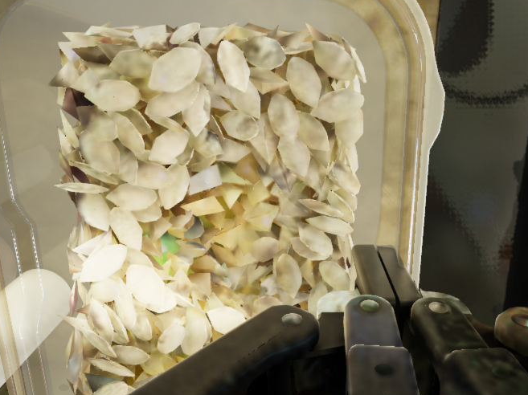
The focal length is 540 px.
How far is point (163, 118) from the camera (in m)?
0.17
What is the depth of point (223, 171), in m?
0.20
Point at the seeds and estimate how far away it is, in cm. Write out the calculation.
Position in the image: (259, 177)
Opposite edges: (77, 221), (356, 206)
Apparent size = sqrt((356 - 77)**2 + (221 - 206)**2) = 279 px
Physical size ~ 9.7 cm
Distance from the camera = focal length * physical size / apparent size = 540 * 9.7 / 279 = 18.8 cm
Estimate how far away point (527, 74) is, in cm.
26.6
